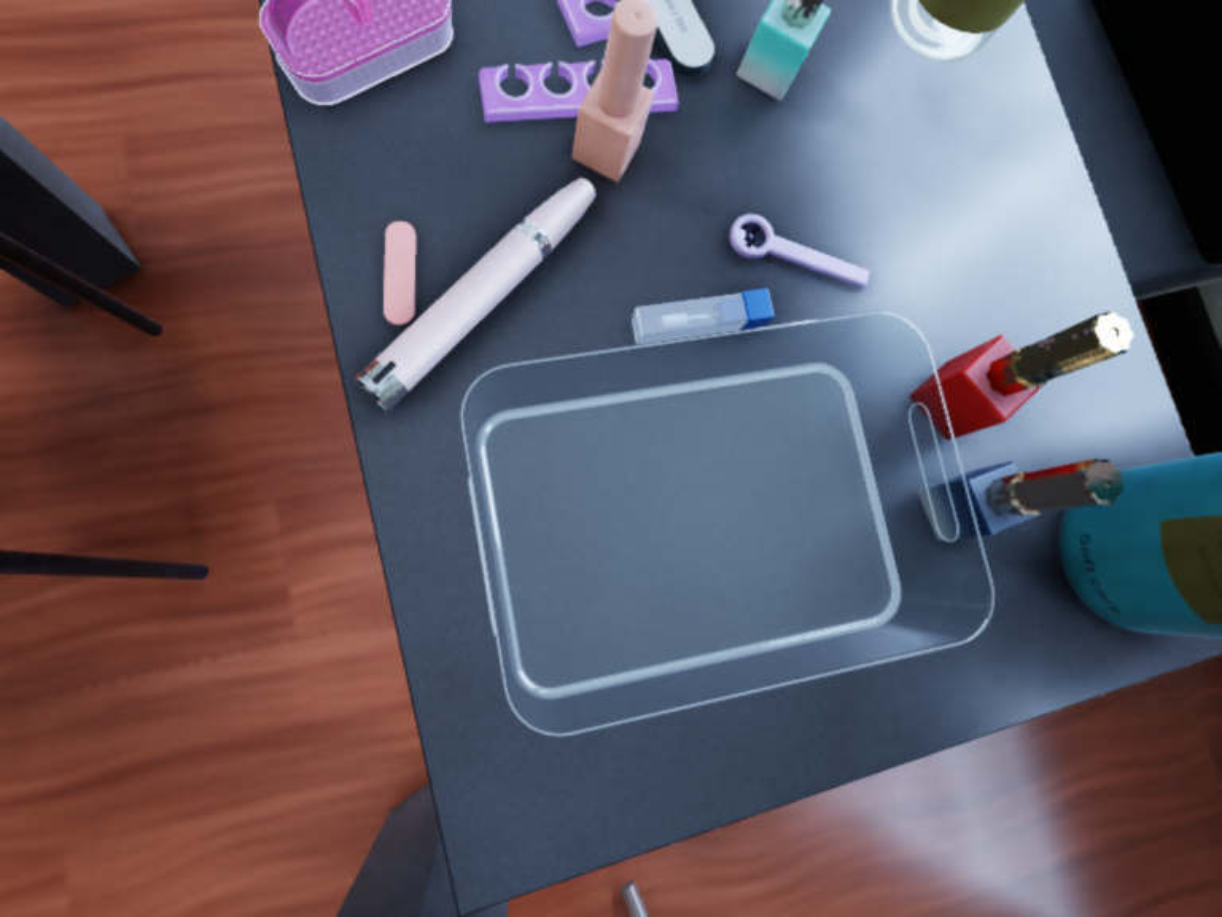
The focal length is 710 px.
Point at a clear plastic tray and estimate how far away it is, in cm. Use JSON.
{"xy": [764, 475], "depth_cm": 32.5}
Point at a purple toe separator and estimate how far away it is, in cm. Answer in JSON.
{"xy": [533, 107], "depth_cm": 33.4}
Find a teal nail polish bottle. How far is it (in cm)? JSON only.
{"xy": [777, 70], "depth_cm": 34.6}
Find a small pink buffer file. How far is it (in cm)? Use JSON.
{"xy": [396, 277], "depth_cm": 31.8}
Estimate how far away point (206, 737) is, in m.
0.939
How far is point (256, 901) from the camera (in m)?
0.916
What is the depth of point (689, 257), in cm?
34.2
